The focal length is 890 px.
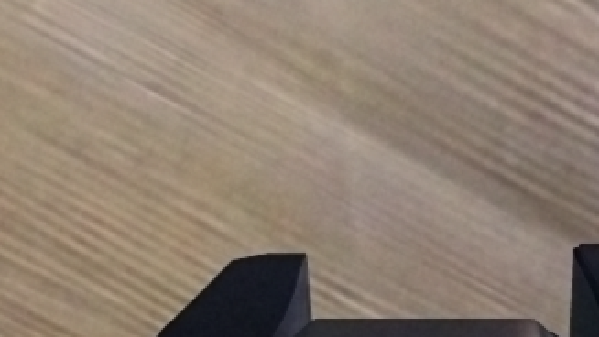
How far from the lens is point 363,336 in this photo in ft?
0.312

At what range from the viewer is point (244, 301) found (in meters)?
0.148

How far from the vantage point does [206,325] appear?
0.463 feet

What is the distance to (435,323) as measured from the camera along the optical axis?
0.096 meters

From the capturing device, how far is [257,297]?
14.9 cm

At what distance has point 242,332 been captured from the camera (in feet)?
0.454

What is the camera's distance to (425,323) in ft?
0.315
